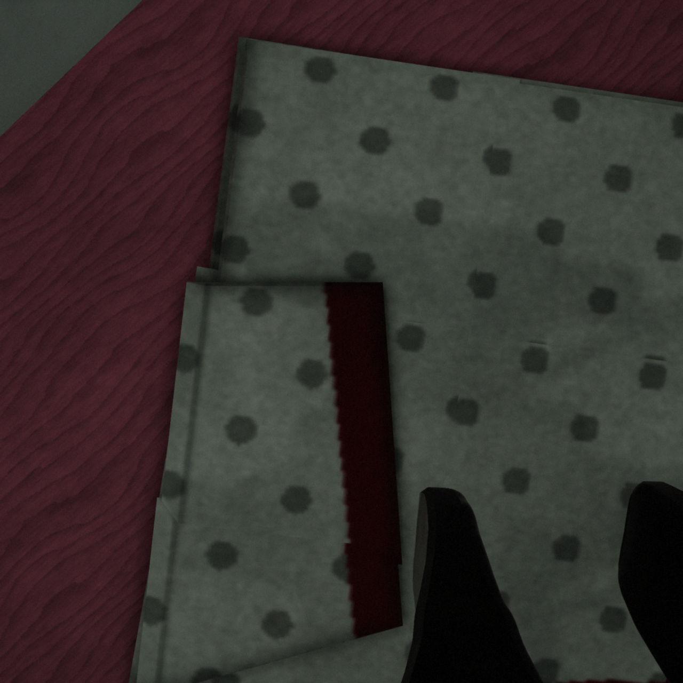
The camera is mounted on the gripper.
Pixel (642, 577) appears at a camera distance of 11.4 cm.
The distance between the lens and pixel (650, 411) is 20.2 cm.
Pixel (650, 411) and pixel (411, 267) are 8.3 cm apart.
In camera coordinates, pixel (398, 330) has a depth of 19.7 cm.
